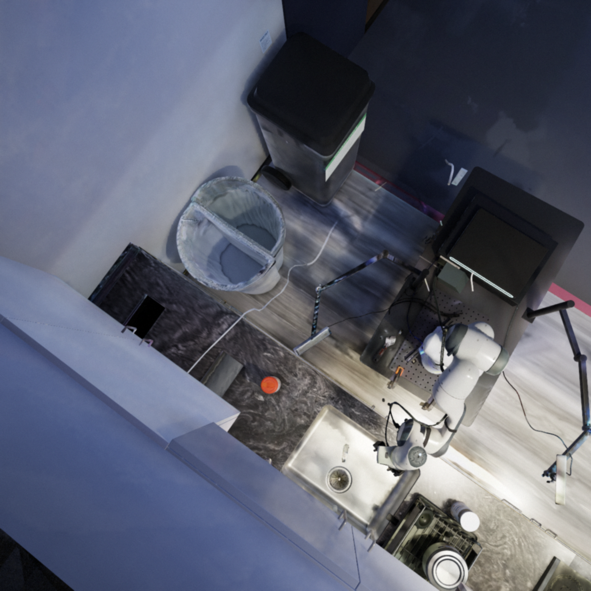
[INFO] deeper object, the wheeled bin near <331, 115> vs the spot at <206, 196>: spot at <206, 196>
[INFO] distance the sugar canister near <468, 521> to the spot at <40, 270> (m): 1.9
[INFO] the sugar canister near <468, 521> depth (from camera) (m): 2.1
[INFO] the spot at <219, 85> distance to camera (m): 2.3
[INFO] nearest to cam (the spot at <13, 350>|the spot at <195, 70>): spot at <13, 350>
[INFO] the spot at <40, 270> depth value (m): 1.9
